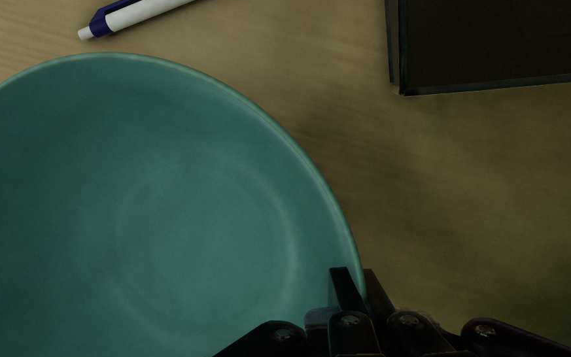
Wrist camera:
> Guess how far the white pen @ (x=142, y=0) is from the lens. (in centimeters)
Somewhere near 25.8 centimeters.
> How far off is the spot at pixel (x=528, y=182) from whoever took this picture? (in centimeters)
It's 25.8 centimeters away.
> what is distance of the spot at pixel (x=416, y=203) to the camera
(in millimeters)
Depth: 269 millimeters.
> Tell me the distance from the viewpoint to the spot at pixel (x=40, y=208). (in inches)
The camera is 8.4 inches from the spot at pixel (x=40, y=208).
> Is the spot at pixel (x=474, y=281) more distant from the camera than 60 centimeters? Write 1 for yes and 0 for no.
0
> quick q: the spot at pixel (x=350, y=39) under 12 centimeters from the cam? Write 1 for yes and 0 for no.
0
